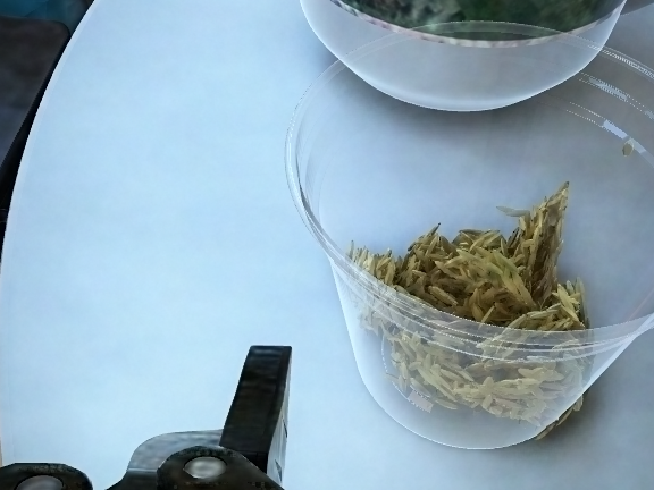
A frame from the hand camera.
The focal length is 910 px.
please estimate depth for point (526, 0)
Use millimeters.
253
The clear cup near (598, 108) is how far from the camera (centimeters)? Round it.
22
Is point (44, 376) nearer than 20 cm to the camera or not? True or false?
false
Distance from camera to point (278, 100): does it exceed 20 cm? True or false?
true
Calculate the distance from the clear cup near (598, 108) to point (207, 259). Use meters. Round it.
0.12
